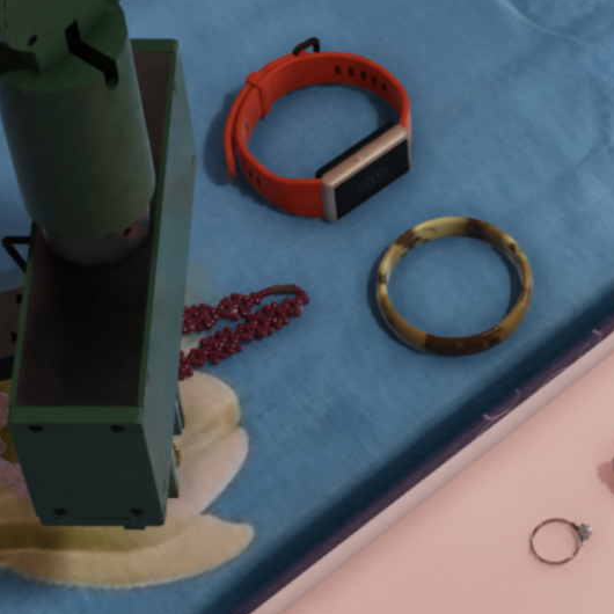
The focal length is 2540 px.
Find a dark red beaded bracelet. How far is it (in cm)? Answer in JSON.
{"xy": [265, 327], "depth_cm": 100.2}
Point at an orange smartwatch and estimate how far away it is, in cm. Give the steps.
Pixel: (270, 82)
Edge pixels: (240, 91), (404, 173)
Size in the image = sqrt((404 - 240)^2 + (173 - 91)^2) = 183 px
Actual size ≈ 7.6 cm
Distance = focal length * actual size / size in the image = 2540 * 7.6 / 183 = 105.5 cm
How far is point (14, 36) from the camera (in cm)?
72.5
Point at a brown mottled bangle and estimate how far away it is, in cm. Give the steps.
Pixel: (497, 239)
Edge pixels: (376, 286), (532, 286)
Size in the image = 532 - 376 = 156 px
Actual size ≈ 6.2 cm
Distance = focal length * actual size / size in the image = 2540 * 6.2 / 156 = 100.9 cm
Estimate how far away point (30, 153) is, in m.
0.777
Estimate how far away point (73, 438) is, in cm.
80.6
